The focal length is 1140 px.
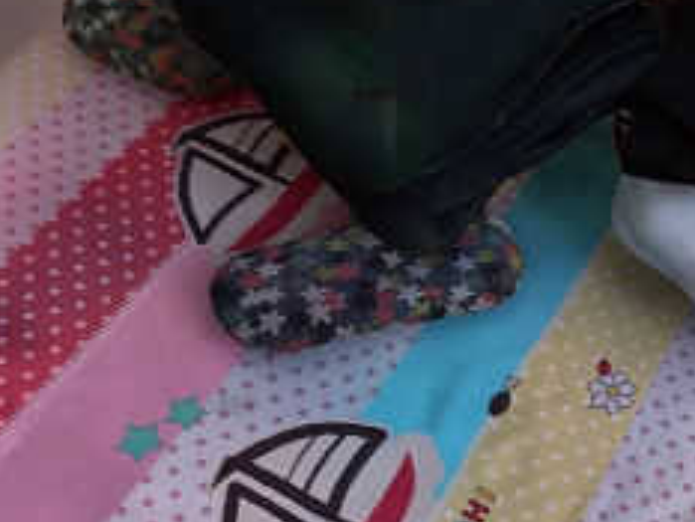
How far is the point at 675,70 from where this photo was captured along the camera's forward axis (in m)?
0.907

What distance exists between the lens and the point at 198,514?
864 millimetres

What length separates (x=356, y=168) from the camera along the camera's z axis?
82.7 cm

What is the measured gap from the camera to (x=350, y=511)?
862 mm

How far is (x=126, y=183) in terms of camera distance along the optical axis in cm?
104.0

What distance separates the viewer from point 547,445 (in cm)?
89.0

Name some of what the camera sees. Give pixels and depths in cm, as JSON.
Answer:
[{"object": "dark floral garment", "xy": [329, 278], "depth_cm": 93.6}]

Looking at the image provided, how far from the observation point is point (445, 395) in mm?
917

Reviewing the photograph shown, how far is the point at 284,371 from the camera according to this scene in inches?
36.62

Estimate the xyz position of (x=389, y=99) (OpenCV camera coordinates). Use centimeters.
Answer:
(3.2, -11.6, 82.1)
